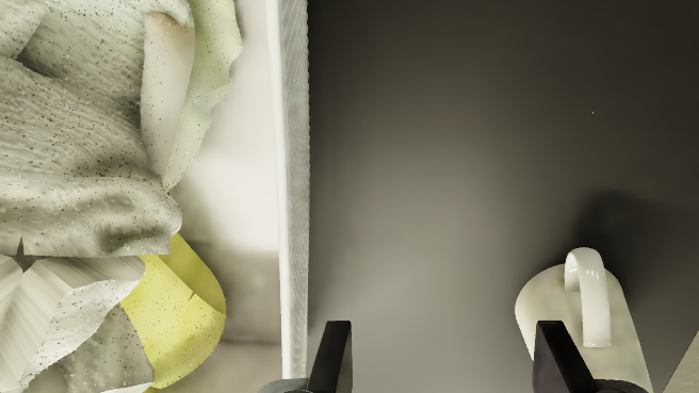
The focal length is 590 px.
Input: depth of pixel 258,156
Report lengths in centimetres.
Output: about 38 cm
Input: Need depth of pixel 517,274 from the camera. Report lengths in centimetres.
Output: about 42 cm
Input: How much further from the lens than pixel 41,279 is pixel 599,129? Report lengths in centimetres.
Output: about 11 cm
